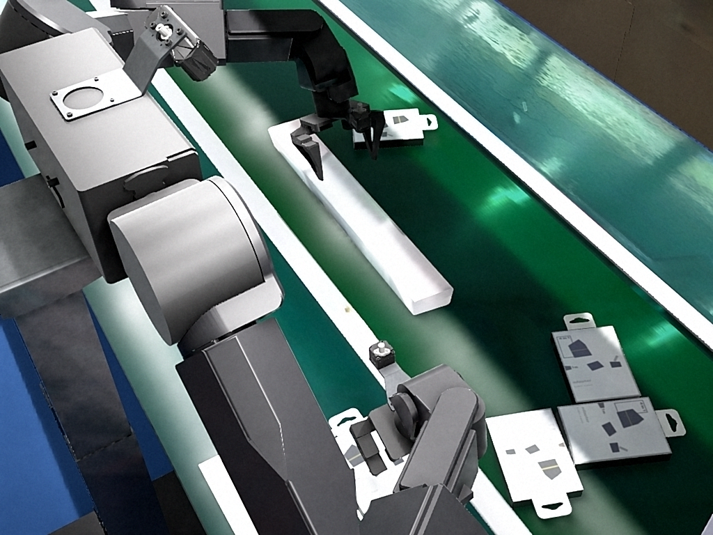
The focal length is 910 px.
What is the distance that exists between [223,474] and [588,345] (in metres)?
0.565

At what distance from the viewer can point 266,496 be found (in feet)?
2.482

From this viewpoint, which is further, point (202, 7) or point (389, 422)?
point (202, 7)

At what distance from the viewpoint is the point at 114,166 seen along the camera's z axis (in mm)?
808

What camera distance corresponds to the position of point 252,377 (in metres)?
0.756

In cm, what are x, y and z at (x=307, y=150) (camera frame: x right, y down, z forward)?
(-7.8, -18.5, 144.4)

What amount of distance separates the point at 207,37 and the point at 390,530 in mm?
845

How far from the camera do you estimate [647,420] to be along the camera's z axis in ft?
4.136

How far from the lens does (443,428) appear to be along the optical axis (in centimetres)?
93.0

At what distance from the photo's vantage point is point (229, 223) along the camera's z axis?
2.498ft

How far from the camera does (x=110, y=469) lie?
113.1 cm

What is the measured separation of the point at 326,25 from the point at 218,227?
2.509ft

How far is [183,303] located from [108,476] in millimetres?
482

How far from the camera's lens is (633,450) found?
1.227 m

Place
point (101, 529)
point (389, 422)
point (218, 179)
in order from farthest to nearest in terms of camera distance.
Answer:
point (101, 529) > point (389, 422) > point (218, 179)

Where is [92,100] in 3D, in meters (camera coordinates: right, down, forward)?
(-0.255, -0.161, 0.881)

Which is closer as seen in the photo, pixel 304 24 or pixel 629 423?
pixel 629 423

